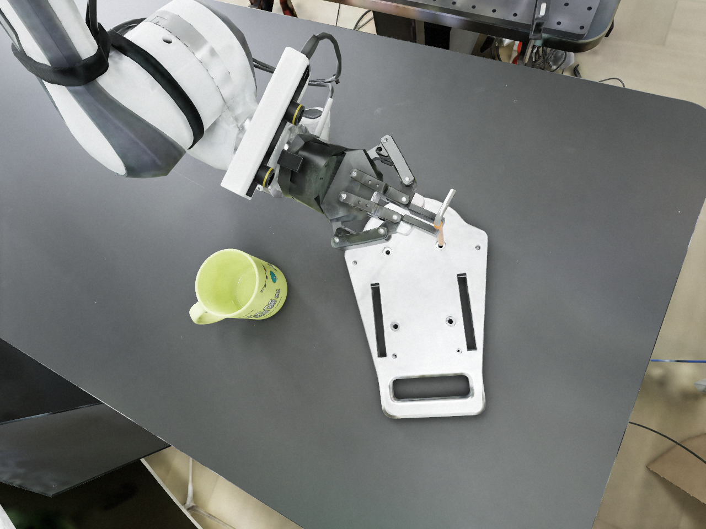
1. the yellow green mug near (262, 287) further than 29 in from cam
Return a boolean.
false
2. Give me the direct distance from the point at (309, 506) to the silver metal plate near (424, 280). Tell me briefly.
Somewhere around 12.9 in.
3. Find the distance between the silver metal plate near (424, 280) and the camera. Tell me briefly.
I'd estimate 19.0 in.
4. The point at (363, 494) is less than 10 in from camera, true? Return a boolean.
false
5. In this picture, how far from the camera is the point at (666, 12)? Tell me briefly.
Around 49.0 in.
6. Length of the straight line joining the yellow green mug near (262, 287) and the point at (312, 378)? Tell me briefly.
Around 5.8 in.
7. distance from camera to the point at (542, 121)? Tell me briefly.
The camera is 20.0 in from the point at (542, 121).
